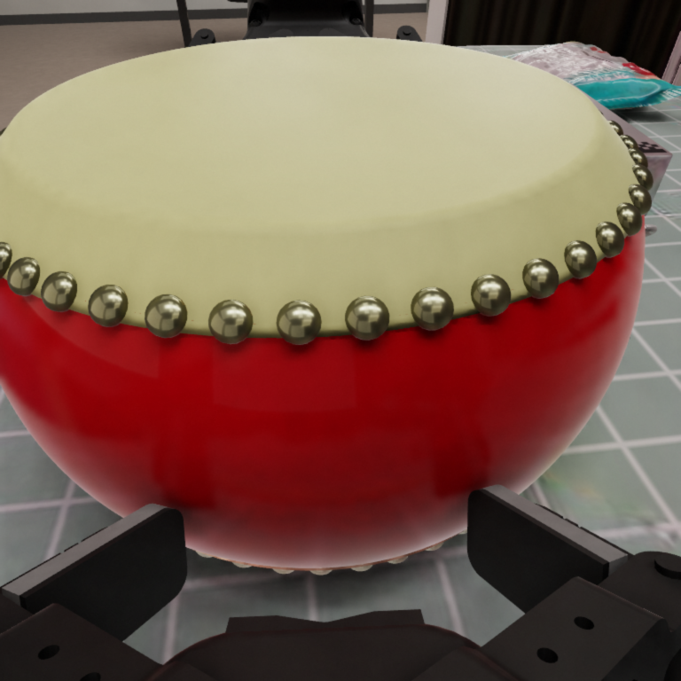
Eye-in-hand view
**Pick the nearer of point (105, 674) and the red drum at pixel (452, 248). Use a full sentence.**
Of point (105, 674) and the red drum at pixel (452, 248), the one in front from the camera's view is point (105, 674).

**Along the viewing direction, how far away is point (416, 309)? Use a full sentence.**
The image puts point (416, 309) at a depth of 3.8 inches.

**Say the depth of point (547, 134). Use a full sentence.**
The camera depth at point (547, 134) is 5.4 inches.

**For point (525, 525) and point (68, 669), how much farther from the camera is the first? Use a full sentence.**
Behind point (68, 669), at a greater camera distance, sits point (525, 525), by 1.8 inches.

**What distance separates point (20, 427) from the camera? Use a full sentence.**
The camera sees point (20, 427) at a depth of 8.9 inches.

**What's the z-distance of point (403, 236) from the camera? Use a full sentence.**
The image puts point (403, 236) at a depth of 4.0 inches.

